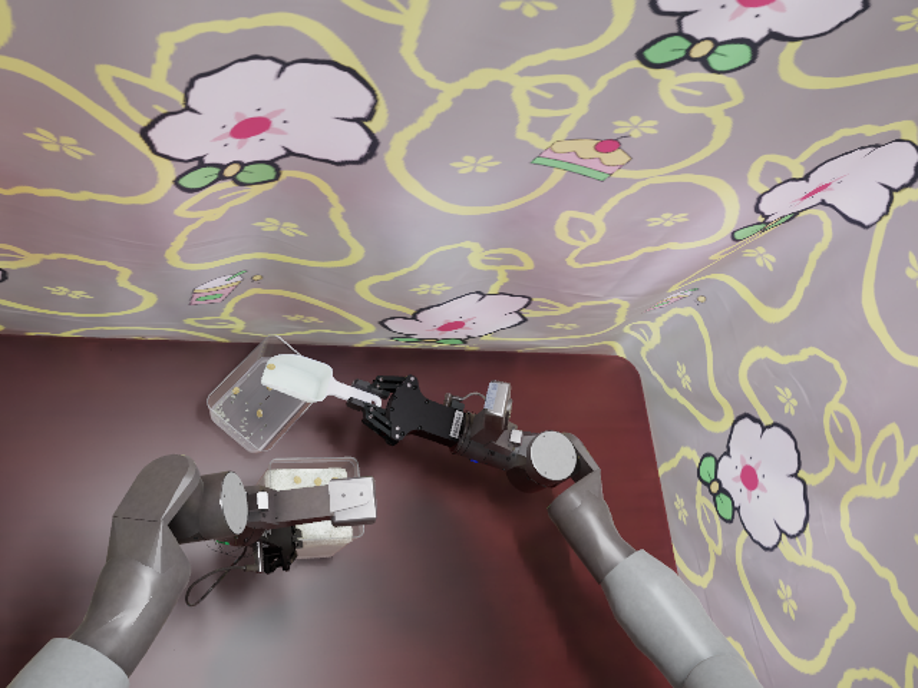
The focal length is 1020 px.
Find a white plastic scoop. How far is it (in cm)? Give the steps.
Position in the image: (304, 370)
Edge pixels: (317, 401), (330, 366)
Span in the image = √((330 − 317)² + (401 − 366)²) = 37 px
True span ≈ 4.6 cm
Depth = focal length × true span / span in the image = 1020 × 4.6 / 37 = 126.8 cm
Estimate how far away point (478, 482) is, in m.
1.445
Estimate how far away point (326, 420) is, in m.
1.396
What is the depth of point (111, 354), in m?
1.321
